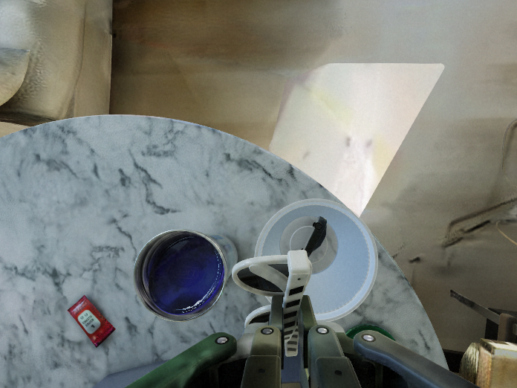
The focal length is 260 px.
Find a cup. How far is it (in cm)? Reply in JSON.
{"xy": [141, 270], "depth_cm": 28.3}
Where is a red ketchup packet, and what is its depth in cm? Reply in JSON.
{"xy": [89, 322], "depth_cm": 39.3}
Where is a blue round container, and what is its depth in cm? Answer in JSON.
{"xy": [177, 281], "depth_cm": 28.2}
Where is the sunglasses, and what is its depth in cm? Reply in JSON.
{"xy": [276, 271], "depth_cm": 13.2}
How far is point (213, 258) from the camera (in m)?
0.284
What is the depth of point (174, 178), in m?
0.397
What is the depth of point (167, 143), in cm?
39.8
